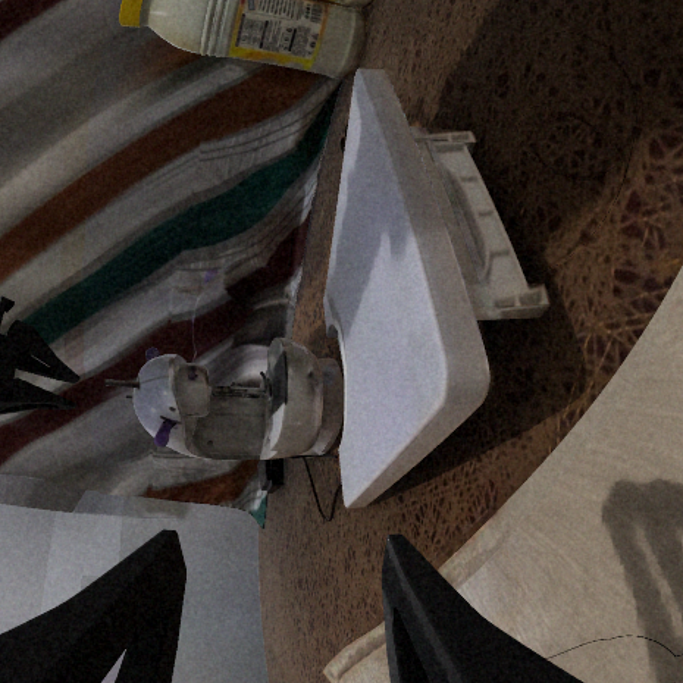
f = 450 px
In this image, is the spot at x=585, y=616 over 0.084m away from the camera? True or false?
True.
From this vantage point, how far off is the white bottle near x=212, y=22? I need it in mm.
Roughly 354mm.
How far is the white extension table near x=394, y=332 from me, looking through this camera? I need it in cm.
Close to 19.3cm.
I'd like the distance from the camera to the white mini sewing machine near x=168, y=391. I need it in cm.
About 33.7cm from the camera.
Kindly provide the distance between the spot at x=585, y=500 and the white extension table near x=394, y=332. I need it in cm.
roughly 10.5cm
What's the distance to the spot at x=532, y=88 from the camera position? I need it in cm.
18.6cm or so.
